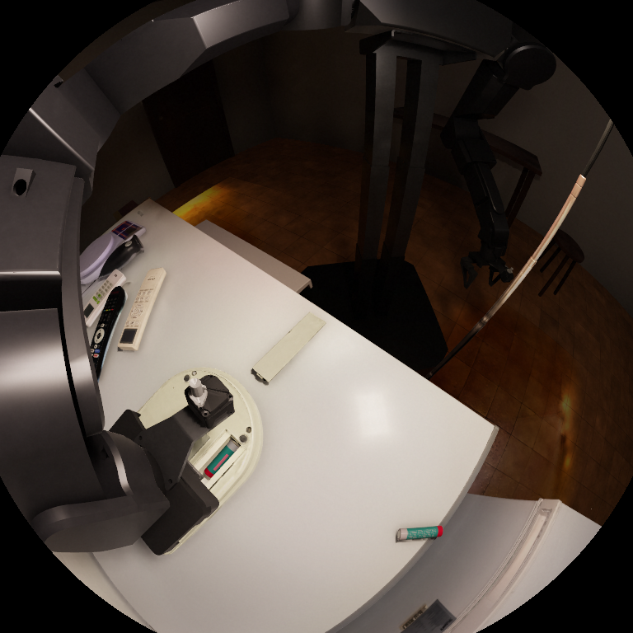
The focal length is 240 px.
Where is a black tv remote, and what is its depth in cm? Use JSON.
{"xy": [120, 299], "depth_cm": 35.8}
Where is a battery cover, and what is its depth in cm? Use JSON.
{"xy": [264, 366], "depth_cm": 28.5}
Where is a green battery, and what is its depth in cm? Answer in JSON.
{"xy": [222, 460], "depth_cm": 20.8}
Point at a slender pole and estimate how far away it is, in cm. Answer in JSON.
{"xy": [525, 269], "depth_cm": 17.1}
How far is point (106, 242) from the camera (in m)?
0.44
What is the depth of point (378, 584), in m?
0.14
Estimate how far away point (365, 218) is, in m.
0.61
